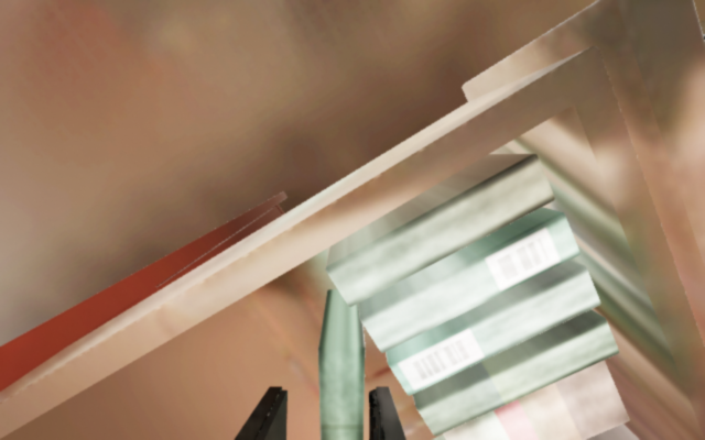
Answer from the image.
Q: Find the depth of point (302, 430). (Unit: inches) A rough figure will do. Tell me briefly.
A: Measured from the camera, point (302, 430) is 8 inches away.
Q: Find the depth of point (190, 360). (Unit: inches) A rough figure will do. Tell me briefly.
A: Measured from the camera, point (190, 360) is 7 inches away.
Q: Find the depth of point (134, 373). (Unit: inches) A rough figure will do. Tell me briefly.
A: Measured from the camera, point (134, 373) is 7 inches away.
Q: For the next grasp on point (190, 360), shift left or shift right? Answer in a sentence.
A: Compared with the jaws, point (190, 360) is off to the left.
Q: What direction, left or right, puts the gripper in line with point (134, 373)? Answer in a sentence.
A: To bring the tool in line with point (134, 373), nudge it left.
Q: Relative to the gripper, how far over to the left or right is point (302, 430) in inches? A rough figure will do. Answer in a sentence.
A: To line the gripper up with point (302, 430), it needs to move 1 inch left.
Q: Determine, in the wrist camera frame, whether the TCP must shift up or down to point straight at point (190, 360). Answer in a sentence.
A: To point straight at point (190, 360), the robot's hand shifts in its camera picture up.
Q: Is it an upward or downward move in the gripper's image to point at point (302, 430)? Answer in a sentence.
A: As shown by the wrist cam, the gripper reaches point (302, 430) in aim by moving down.
